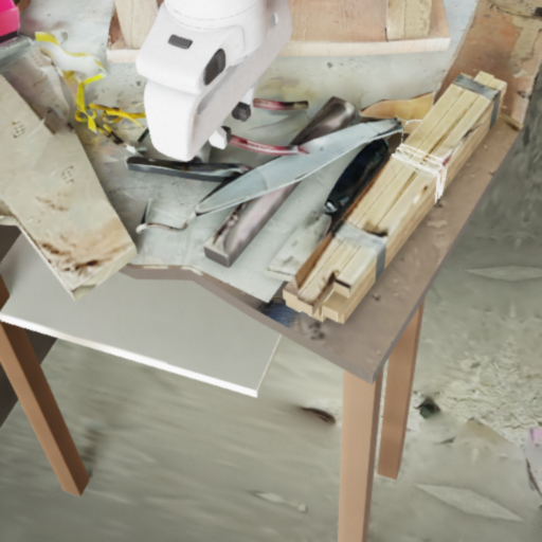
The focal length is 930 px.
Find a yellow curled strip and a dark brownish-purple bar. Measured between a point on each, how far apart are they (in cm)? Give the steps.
Yellow curled strip: at (49, 36), depth ~ 107.7 cm
Dark brownish-purple bar: at (244, 213), depth ~ 87.4 cm
Difference across the image ~ 31.7 cm
Depth difference = 107.7 - 87.4 = 20.3 cm
Straight-line distance = sqrt(difference across the image**2 + depth difference**2) = sqrt(31.7**2 + 20.3**2) = 37.6 cm
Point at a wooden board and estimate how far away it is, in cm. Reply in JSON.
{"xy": [30, 198], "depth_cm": 90.9}
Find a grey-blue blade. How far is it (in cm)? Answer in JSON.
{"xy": [234, 193], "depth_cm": 88.6}
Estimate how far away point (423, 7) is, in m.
1.003
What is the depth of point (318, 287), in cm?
79.0
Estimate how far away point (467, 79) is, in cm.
94.5
